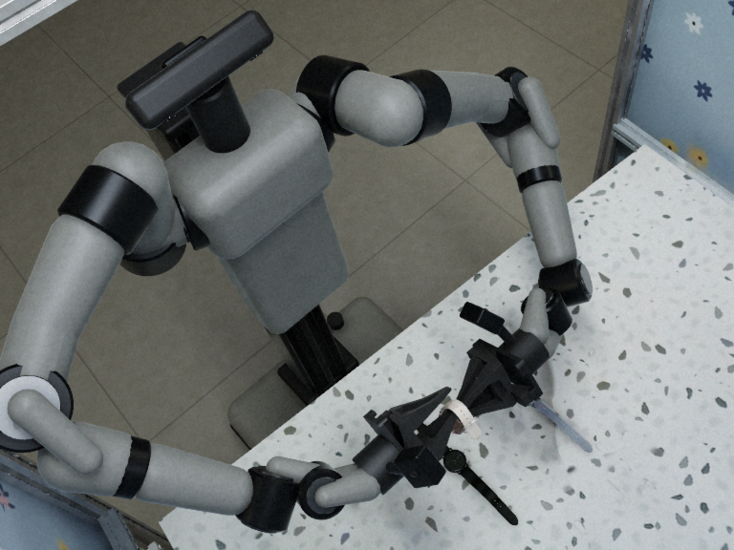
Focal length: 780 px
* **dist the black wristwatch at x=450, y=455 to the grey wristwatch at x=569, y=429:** 18.5 centimeters
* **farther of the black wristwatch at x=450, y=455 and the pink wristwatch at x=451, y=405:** the black wristwatch
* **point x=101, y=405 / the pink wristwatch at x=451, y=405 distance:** 149.8 centimeters
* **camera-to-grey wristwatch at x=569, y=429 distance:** 118.7 centimeters
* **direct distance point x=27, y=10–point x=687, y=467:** 103.3 centimeters
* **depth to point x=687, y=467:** 114.5 centimeters
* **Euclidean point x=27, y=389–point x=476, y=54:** 217.1 centimeters
